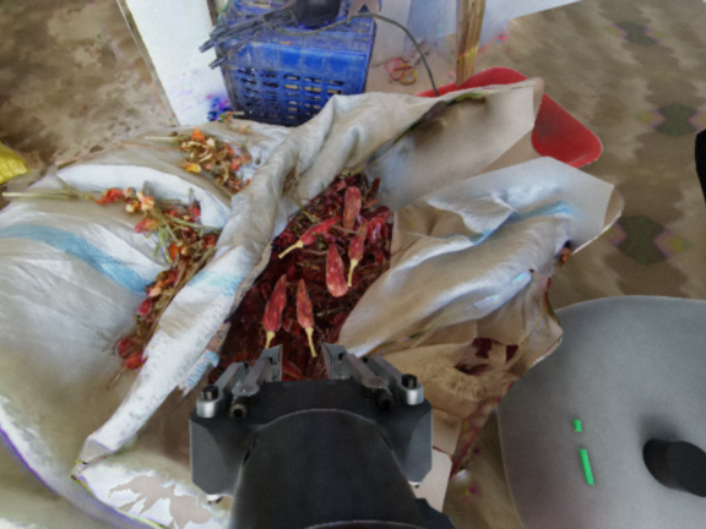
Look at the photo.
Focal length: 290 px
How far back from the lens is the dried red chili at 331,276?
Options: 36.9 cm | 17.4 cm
36.9 cm
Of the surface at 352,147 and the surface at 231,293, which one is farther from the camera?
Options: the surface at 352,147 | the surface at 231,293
the surface at 352,147
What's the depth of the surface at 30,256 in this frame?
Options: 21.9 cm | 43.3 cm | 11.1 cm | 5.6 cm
21.9 cm
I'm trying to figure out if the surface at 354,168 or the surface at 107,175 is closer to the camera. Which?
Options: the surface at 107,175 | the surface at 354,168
the surface at 107,175
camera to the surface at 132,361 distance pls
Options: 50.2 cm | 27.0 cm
27.0 cm
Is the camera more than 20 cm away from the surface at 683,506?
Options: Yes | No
Yes
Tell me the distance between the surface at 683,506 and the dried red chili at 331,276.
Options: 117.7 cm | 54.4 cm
54.4 cm
